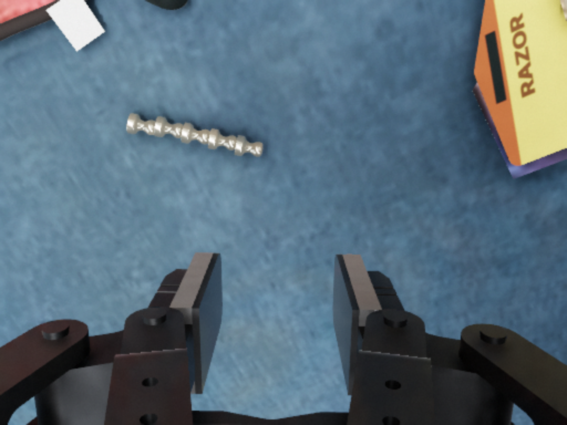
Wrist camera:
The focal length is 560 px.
**Question:** What's the range from the camera to point (53, 12)? Reply in plain English.
**Answer:** It's roughly 0.31m from the lens.

**Question:** Compute the depth of point (554, 115) in camera coordinates. Reply in plain English.
**Answer:** Close to 0.31m.

**Question:** Of point (548, 131) and point (310, 415), which one is farther from the camera? Reply in plain English.
**Answer:** The more distant is point (548, 131).

